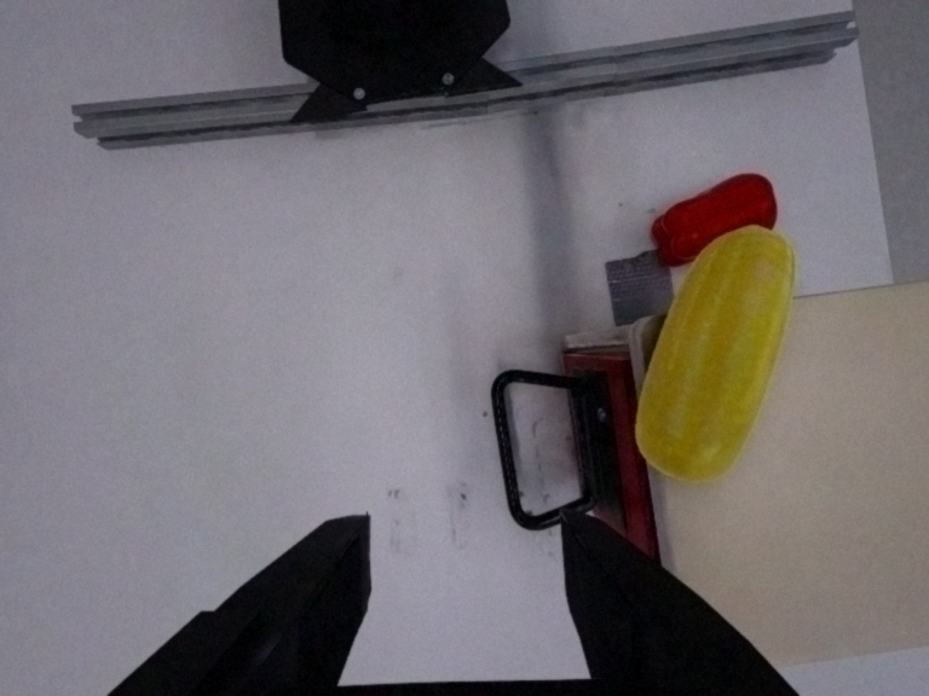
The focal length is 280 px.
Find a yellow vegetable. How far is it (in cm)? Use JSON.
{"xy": [716, 380], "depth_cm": 8.7}
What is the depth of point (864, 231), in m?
0.225
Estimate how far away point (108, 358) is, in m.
0.224
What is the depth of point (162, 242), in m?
0.227
